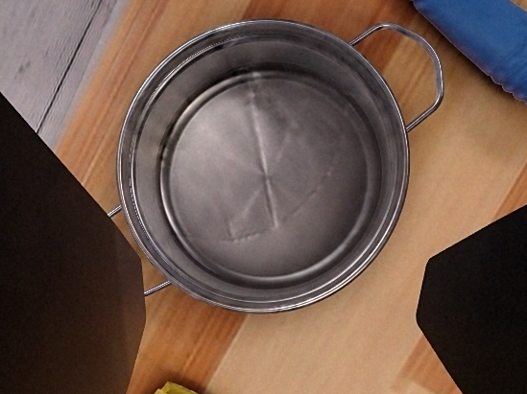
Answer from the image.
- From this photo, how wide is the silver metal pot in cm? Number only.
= 10
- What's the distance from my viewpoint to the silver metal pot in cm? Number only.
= 18
